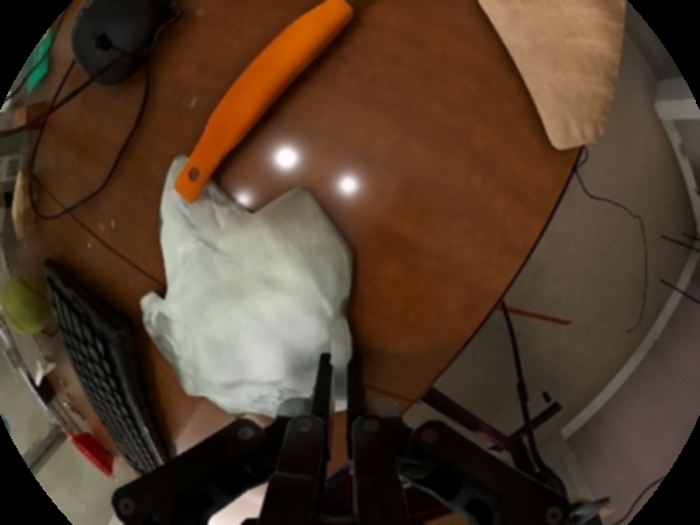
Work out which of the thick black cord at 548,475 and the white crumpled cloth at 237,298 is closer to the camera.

white crumpled cloth

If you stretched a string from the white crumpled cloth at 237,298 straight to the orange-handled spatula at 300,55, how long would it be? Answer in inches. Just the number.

4.0

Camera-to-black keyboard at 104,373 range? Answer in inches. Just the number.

4.9

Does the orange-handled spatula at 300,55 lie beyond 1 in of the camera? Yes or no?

yes

